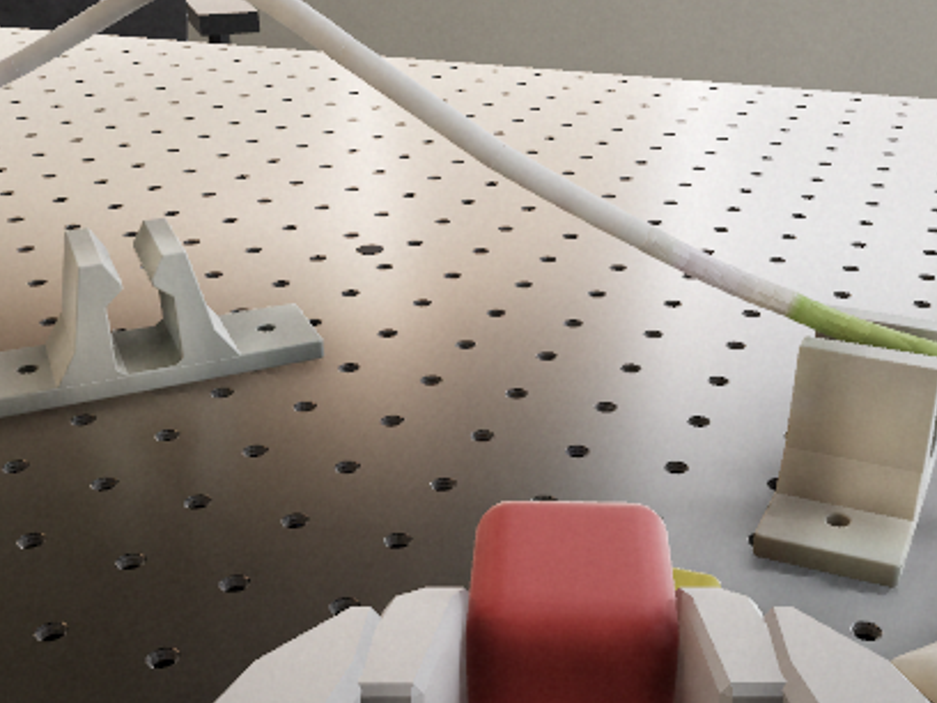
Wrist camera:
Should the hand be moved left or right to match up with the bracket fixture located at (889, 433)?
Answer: right
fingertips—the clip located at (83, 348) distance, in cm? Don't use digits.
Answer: twenty-one centimetres
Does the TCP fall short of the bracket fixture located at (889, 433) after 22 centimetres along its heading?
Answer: nope
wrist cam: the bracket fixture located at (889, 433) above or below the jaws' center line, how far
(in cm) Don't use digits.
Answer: two centimetres up
